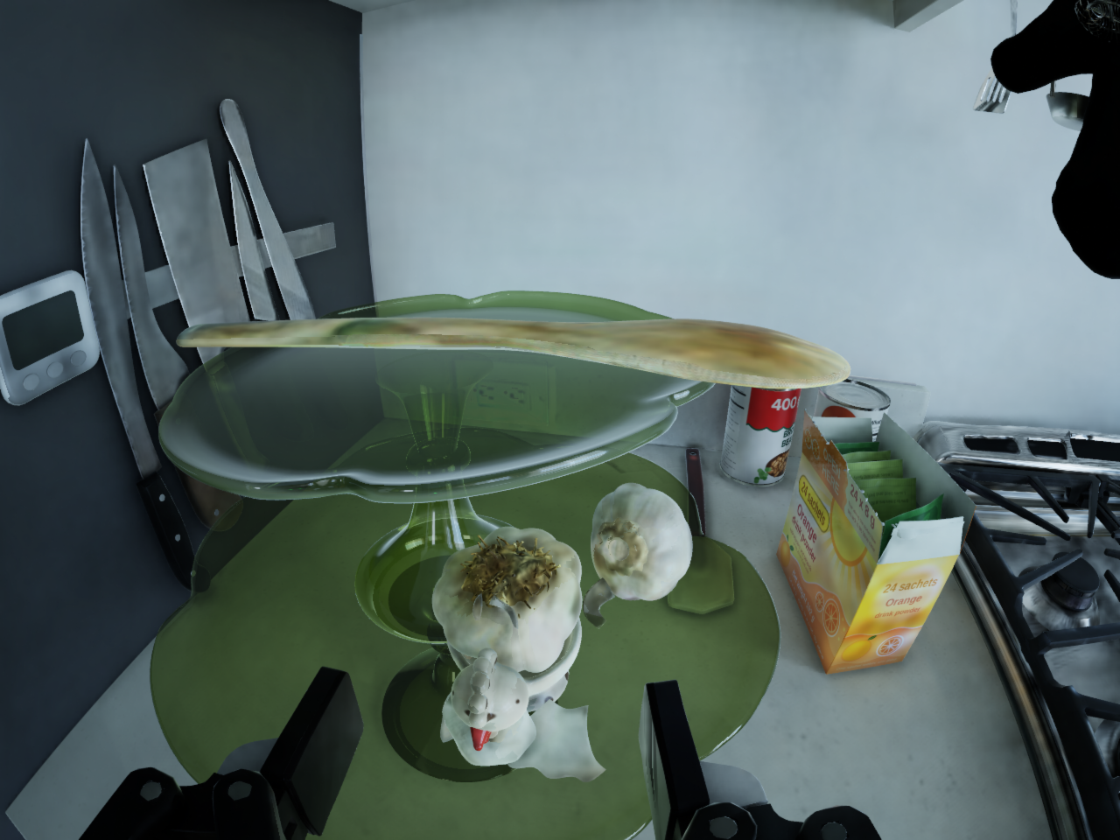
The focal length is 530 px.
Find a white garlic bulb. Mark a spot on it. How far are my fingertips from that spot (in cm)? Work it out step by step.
Where the fingertips would meet: at (498, 688), depth ~ 12.0 cm
White garlic bulb: at (521, 570), depth ~ 16.1 cm
Forward = object depth - fingertip depth = 16.1 - 12.0 = 4.1 cm
Right of the fingertips ~ 0.3 cm
Down from the fingertips ~ -2.0 cm
Total distance = sqrt(forward**2 + right**2 + down**2) = sqrt(4.1**2 + 0.3**2 + (-2.0)**2) = 4.6 cm
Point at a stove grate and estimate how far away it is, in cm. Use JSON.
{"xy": [983, 549], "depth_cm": 34.5}
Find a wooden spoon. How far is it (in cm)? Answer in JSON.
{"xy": [644, 351], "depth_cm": 16.0}
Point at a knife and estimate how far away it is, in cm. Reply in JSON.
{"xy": [166, 178], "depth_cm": 29.0}
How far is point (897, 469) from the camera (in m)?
0.329
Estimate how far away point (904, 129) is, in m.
0.411
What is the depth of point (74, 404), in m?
0.250
